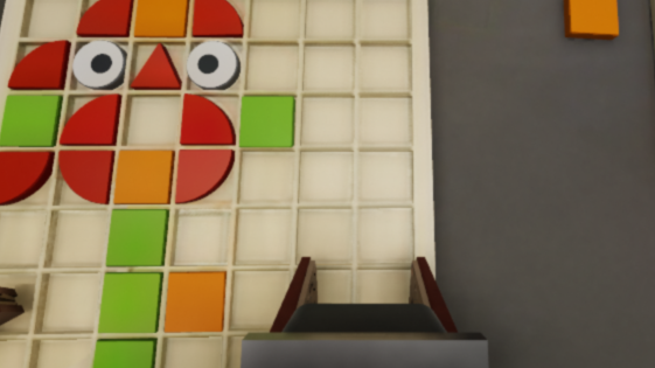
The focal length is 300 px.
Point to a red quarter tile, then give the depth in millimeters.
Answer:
(29,174), 164 millimeters

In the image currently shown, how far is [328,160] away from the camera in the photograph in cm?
15.2

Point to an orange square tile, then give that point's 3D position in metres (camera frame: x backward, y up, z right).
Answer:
(585, 19), at (-0.141, 0.088, 0.138)

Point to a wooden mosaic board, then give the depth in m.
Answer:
(373,116), 0.152 m

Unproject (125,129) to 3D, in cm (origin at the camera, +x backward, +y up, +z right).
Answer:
(-16.3, 2.8, -9.8)

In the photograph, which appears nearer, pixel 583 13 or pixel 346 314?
pixel 346 314

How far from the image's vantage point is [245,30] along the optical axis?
0.160 meters

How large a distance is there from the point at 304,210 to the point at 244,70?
77 millimetres

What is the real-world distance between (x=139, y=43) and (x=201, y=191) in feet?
0.283

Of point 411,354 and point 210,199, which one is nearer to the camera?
point 411,354

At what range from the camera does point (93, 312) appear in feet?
0.521

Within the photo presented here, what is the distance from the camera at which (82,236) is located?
163 millimetres

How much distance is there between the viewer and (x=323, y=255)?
0.149 meters

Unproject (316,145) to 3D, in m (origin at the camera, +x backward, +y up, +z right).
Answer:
(-0.154, 0.020, -0.004)

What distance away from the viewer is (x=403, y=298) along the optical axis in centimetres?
14.3

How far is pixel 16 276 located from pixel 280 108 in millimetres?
146

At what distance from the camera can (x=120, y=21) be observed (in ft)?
0.546

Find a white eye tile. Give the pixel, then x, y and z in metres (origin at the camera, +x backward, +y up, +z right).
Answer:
(202,71), at (-0.159, 0.057, -0.061)

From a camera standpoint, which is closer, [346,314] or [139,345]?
[346,314]

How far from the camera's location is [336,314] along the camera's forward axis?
0.046 metres

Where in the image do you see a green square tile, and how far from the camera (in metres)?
(119, 298), 0.153 metres

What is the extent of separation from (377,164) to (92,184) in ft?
0.448
